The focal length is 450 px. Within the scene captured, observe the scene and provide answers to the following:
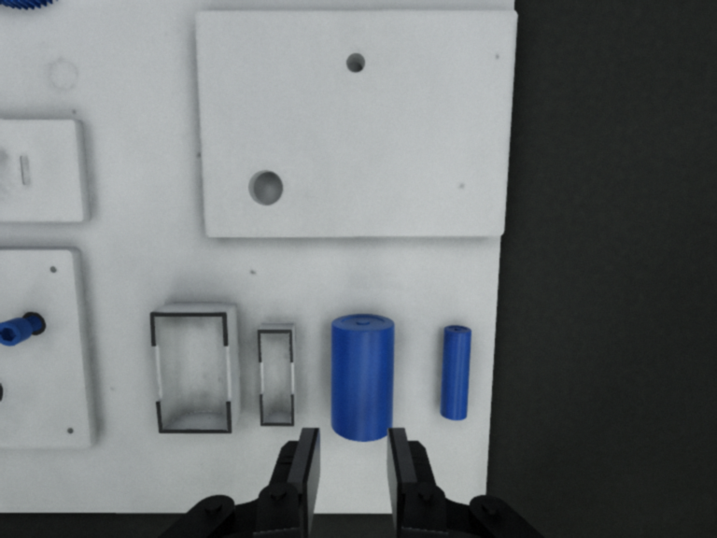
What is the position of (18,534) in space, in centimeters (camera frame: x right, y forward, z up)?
(-21.1, 27.6, -16.4)

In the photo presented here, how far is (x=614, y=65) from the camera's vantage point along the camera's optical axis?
0.763 ft

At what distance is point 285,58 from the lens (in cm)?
21.2

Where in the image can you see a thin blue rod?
(461,339)

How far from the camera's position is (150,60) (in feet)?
0.74

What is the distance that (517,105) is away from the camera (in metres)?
0.24

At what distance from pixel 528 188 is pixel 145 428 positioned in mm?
255

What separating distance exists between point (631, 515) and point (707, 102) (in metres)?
0.24

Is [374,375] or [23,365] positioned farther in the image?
[23,365]

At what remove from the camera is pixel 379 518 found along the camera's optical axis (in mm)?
275

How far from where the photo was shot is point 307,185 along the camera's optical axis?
22.2cm

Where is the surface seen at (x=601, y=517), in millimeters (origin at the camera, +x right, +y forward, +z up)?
(150, 275, -153)

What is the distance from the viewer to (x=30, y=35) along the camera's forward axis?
0.733 ft

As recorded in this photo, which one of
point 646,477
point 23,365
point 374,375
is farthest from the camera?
point 646,477

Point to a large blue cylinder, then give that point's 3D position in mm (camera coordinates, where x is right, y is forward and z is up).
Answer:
(368, 358), at (5, 217, -43)

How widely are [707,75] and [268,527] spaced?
0.29 meters

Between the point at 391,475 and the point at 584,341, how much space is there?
155 millimetres

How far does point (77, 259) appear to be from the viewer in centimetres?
23.7
